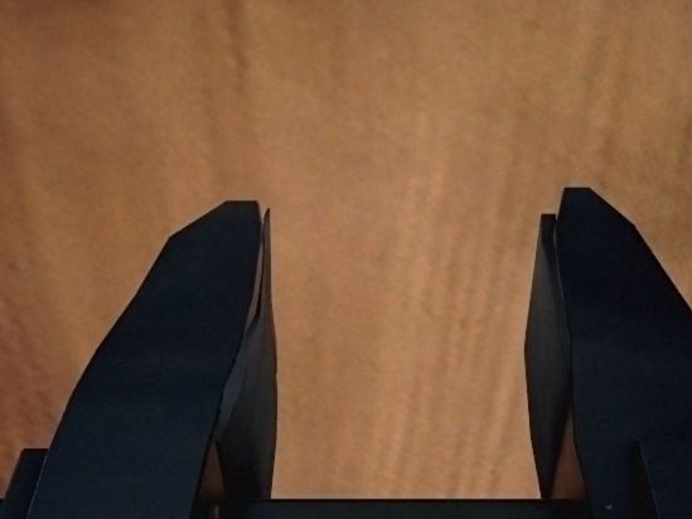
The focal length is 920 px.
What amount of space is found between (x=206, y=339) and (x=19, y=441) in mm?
173

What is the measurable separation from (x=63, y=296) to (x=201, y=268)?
129 millimetres

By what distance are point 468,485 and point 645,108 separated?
115mm

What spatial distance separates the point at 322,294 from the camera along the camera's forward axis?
0.223m

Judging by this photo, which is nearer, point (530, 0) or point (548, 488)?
point (548, 488)

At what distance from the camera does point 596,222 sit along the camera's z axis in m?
0.113

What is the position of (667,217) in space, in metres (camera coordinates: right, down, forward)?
(0.074, -0.010, 0.210)

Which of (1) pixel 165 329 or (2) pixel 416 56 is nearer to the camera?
(1) pixel 165 329

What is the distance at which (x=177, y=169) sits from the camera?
207 millimetres

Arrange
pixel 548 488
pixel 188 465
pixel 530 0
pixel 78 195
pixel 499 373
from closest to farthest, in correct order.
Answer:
pixel 188 465 → pixel 548 488 → pixel 530 0 → pixel 78 195 → pixel 499 373

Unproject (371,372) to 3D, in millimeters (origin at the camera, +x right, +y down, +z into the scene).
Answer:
(6, 29, 235)

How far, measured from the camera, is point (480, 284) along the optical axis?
221 millimetres

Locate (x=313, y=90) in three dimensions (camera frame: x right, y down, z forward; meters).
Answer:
(-0.007, -0.036, 0.197)

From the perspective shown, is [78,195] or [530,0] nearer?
[530,0]

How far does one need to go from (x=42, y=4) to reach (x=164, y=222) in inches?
2.12

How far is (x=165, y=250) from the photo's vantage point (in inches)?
4.35

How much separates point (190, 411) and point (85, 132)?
12.8 cm

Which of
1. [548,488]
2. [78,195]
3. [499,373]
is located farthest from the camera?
[499,373]

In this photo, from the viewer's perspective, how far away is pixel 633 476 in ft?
0.283

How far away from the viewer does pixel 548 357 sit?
4.14 inches

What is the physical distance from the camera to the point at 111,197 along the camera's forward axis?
211mm

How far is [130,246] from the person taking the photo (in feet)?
0.714

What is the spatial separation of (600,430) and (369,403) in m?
0.153
